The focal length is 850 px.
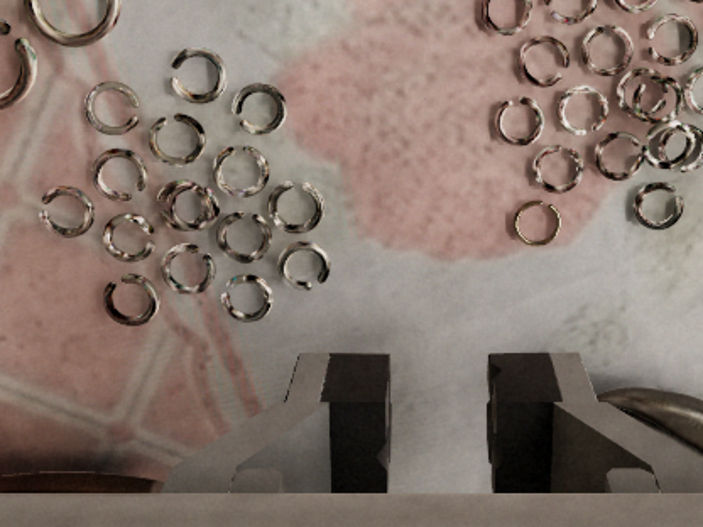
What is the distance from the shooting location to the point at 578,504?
0.089 meters

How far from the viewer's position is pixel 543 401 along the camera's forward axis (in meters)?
0.123

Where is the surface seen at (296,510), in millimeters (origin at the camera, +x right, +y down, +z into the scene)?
(-5, 24, 90)

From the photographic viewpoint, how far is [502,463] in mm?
128

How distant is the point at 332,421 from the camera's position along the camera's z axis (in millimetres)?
127

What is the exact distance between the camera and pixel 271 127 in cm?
14.6

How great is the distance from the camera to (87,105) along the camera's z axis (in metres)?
0.147

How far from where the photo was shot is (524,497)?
0.299 feet

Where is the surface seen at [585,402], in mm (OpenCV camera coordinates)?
(34, 19, 122)

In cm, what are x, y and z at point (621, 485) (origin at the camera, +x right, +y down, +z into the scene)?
(3.2, 2.6, 10.3)

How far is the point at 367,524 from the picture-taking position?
8.7 centimetres

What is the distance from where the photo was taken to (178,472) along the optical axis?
0.362 feet
